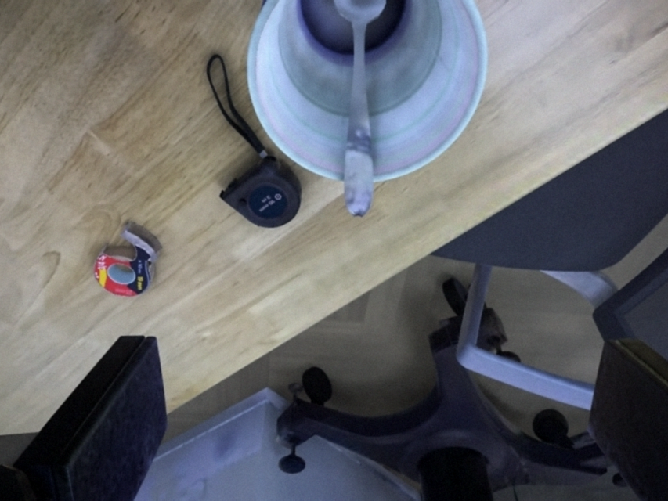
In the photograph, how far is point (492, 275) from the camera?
148.6cm

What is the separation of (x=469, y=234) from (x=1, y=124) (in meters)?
0.631

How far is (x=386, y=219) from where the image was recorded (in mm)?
533

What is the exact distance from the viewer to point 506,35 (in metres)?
0.421

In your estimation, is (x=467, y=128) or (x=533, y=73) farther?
(x=467, y=128)

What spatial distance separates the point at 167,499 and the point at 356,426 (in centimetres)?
75.2

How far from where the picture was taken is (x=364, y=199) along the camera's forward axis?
0.717 ft

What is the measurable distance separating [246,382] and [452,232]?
138.5cm

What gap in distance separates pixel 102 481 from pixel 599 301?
0.973 m

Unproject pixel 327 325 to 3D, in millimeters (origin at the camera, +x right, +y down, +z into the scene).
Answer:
(-20, 232, 1603)

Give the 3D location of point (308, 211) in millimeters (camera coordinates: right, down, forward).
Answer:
(-26, -39, 526)

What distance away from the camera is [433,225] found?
21.19 inches

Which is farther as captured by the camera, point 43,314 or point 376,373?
point 376,373

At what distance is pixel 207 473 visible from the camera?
171.8cm

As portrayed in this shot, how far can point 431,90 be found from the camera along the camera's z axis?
24.2 cm

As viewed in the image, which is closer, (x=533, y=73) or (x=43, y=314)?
(x=533, y=73)

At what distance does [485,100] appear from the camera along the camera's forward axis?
45.5cm

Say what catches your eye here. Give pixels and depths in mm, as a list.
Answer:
- tape dispenser [142, 253]: 533 mm
- metal utensil [356, 162]: 224 mm
- tape measure [264, 192]: 472 mm
